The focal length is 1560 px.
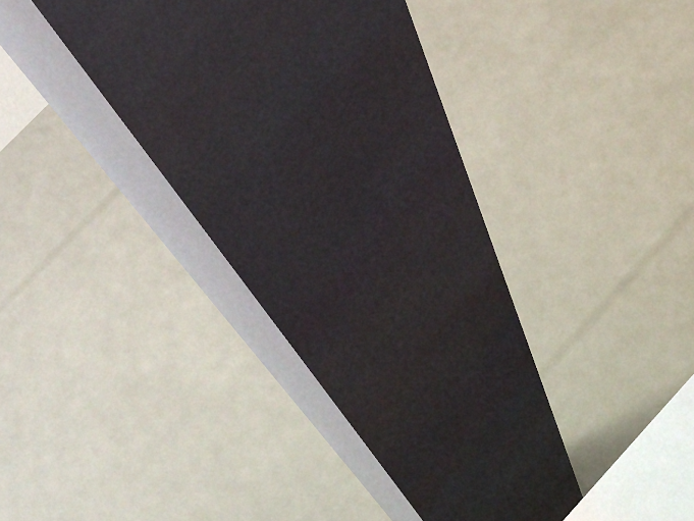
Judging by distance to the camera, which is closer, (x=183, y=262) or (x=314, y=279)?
(x=314, y=279)

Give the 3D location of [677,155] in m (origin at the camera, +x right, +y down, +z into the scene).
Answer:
(0.402, -0.128, 1.898)

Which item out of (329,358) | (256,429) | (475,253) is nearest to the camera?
(329,358)

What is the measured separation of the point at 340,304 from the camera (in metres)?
0.865

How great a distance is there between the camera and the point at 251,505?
1846mm

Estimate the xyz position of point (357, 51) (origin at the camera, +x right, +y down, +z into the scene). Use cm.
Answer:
(0.5, -9.6, 71.6)

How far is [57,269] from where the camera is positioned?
6.677 feet

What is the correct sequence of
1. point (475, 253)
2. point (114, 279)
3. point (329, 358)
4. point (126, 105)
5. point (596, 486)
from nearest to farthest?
point (596, 486)
point (126, 105)
point (329, 358)
point (475, 253)
point (114, 279)

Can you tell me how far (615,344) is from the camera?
5.976 ft

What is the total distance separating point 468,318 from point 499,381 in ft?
0.439

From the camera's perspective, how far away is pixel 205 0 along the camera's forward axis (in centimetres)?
61.1

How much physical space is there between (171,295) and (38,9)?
4.744 ft

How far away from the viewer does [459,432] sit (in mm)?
1138

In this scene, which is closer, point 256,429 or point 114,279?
point 256,429

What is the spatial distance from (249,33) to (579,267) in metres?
1.269

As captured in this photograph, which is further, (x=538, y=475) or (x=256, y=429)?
(x=256, y=429)

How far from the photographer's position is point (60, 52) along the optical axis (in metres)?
0.595

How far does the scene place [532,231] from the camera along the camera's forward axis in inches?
74.88

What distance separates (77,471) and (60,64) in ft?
4.424

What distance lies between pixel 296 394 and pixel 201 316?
0.823m

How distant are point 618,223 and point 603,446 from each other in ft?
0.912

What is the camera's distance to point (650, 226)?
6.133ft

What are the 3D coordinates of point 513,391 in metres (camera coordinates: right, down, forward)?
(0.125, 0.098, 1.169)
